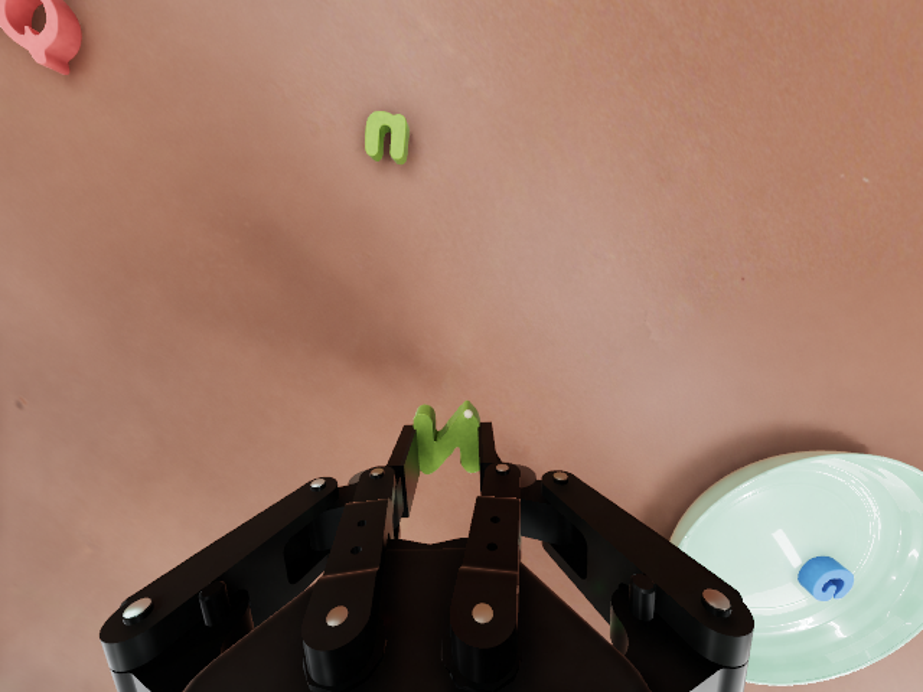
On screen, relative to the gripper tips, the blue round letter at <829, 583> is lower.
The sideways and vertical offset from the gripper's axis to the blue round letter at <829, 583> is 0.280 m right and 0.148 m down.
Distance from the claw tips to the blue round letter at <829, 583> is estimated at 0.324 m.
